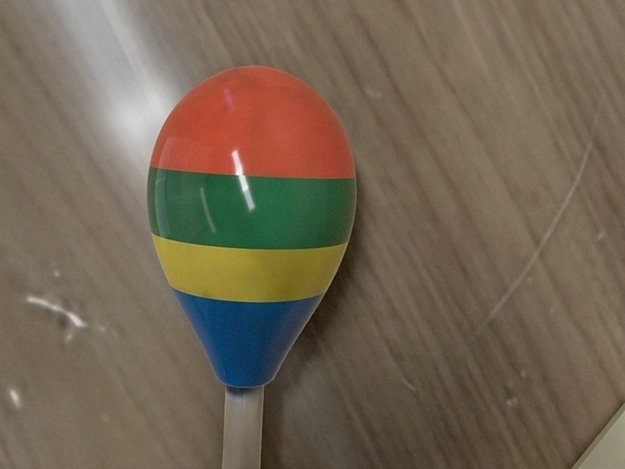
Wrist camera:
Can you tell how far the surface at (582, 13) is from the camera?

about 21.3 centimeters

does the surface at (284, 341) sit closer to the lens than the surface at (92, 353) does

yep

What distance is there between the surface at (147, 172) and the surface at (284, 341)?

about 7.6 centimeters

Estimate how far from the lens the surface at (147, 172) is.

about 20.4 centimeters

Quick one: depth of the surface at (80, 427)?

about 20.3 centimeters

